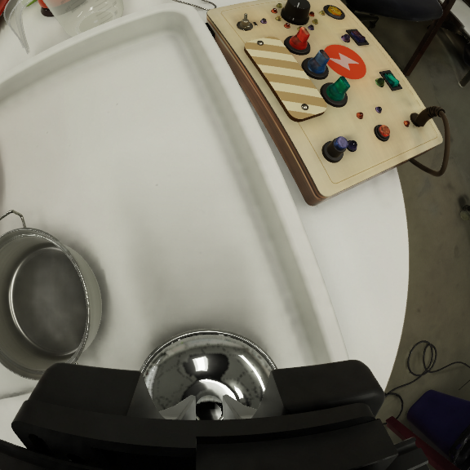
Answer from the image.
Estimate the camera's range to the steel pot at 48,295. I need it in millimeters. roughly 182 millimetres
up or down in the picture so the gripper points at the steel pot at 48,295 up
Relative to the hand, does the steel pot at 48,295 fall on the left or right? left
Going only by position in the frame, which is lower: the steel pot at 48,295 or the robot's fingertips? the robot's fingertips
